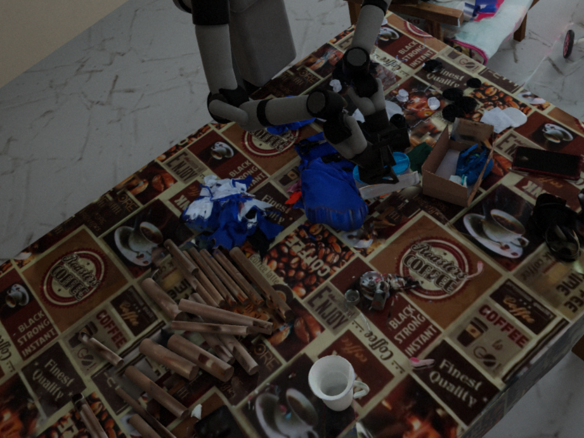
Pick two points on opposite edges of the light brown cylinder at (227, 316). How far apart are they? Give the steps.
Real size: about 22.5 cm
Edge pixels: (178, 303), (272, 329)
Size in pixels = sqrt((272 - 178)^2 + (329 - 303)^2) = 98 px
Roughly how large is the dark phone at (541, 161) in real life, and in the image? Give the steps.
Real size: about 16.0 cm
Edge pixels: (514, 157), (581, 169)
Size in pixels = sqrt((581 - 514)^2 + (169 - 157)^2) = 68 px
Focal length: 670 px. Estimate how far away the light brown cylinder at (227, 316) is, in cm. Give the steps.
Depth = focal length * real size / size in pixels = 670 * 22.5 / 98 = 153.8 cm
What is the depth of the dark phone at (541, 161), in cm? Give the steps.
Depth = focal length * real size / size in pixels = 670 * 16.0 / 68 = 157.6 cm
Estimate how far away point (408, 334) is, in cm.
146.4
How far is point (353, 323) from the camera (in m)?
1.501
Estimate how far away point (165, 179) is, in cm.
186.2
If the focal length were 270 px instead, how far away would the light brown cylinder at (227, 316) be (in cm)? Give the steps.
Depth = focal length * real size / size in pixels = 270 * 22.5 / 98 = 62.0 cm
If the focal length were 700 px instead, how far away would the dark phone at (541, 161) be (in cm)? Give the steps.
Depth = focal length * real size / size in pixels = 700 * 16.0 / 68 = 164.7 cm
